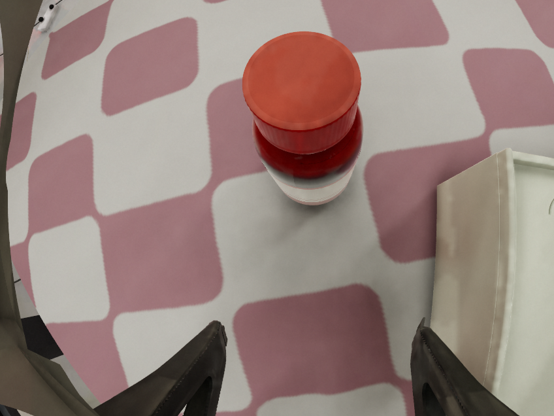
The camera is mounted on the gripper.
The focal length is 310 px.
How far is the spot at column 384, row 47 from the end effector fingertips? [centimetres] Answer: 18.0
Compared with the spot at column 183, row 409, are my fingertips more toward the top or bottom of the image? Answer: top
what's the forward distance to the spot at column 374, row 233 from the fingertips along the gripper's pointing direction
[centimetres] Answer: 7.8
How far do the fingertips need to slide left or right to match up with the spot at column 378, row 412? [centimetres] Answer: 3.6 right
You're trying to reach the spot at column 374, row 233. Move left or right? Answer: right
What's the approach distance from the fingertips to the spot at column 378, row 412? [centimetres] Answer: 1.5
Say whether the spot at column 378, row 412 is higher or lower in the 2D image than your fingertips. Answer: lower
